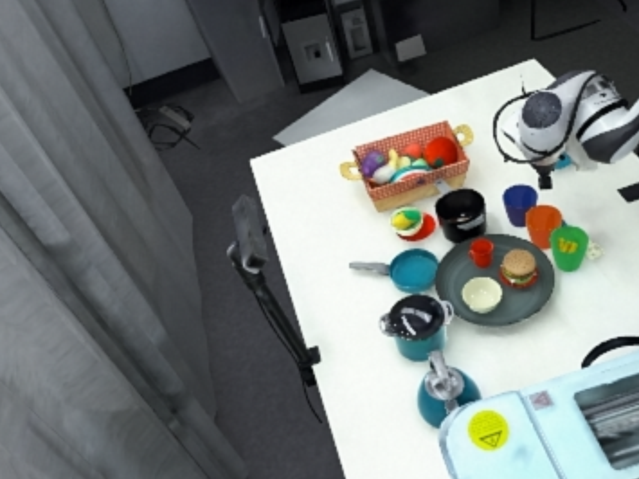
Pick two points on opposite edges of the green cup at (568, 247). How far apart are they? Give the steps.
Physical size ≈ 9.9 cm
Edge pixels: (568, 225), (568, 271)
Size in the image = 271 - 225 = 46 px
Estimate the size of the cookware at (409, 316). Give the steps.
Physical size ≈ 11.0 cm
Edge pixels: (389, 316), (444, 316)
Size in the image = 444 - 389 = 55 px
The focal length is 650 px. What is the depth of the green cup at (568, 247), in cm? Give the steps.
Distance from the camera = focal length · physical size / size in the image = 650 · 9.9 / 46 = 139.9 cm
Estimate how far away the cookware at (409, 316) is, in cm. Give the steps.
Distance from the camera = focal length · physical size / size in the image = 650 · 11.0 / 55 = 130.0 cm
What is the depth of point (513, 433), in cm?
95.7
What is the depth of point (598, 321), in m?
1.294
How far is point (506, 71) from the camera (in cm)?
194.3
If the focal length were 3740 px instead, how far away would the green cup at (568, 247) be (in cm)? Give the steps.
Distance from the camera = focal length · physical size / size in the image = 3740 · 9.9 / 46 = 804.9 cm
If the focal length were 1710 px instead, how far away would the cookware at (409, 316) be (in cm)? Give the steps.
Distance from the camera = focal length · physical size / size in the image = 1710 · 11.0 / 55 = 342.0 cm
